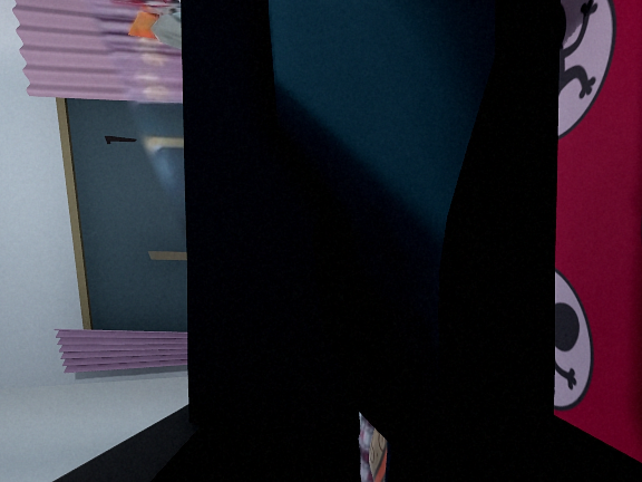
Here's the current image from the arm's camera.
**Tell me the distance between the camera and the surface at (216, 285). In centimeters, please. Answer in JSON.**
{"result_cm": 6.9}

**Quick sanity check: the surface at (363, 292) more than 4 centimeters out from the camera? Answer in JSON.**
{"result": true}

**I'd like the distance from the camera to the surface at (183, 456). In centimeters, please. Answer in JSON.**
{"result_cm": 6.2}

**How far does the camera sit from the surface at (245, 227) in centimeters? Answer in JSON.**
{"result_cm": 6.8}

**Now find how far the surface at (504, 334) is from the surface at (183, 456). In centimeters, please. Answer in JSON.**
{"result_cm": 5.7}

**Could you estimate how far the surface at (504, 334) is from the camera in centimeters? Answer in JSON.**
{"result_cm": 6.4}

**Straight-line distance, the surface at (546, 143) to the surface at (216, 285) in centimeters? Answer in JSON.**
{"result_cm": 6.2}

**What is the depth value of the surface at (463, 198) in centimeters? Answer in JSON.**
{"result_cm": 6.3}

